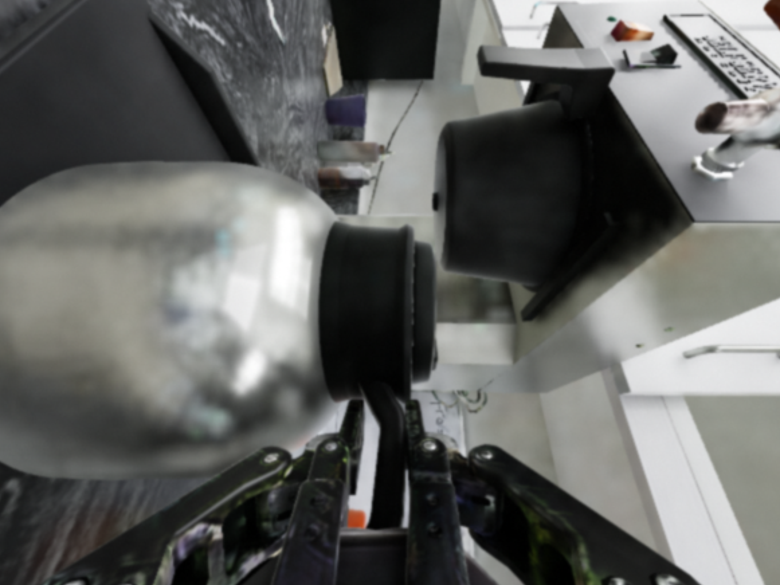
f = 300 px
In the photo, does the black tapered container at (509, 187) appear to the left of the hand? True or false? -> False
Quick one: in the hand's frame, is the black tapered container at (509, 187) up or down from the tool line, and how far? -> Just 0.128 metres up.
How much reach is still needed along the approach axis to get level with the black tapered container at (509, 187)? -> Looks like 0.058 metres.
